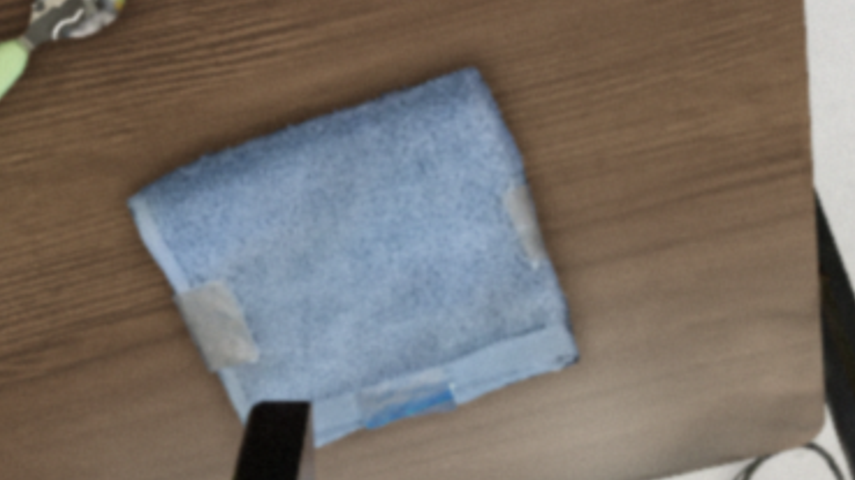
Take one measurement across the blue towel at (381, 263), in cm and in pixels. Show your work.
Real span ≈ 17.0 cm
Opposite edges: (187, 328), (535, 212)
Span in pixels = √((535 − 187)² + (328 − 212)²) = 367 px
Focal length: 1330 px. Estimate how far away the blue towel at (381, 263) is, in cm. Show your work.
Distance = focal length × real span / span in pixels = 1330 × 17.0 / 367 = 61.6 cm
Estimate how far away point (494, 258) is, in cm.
61.3
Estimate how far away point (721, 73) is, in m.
0.580
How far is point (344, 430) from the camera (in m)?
0.660
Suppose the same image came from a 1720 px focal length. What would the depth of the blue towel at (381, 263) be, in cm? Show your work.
Distance = focal length × real span / span in pixels = 1720 × 17.0 / 367 = 79.7 cm
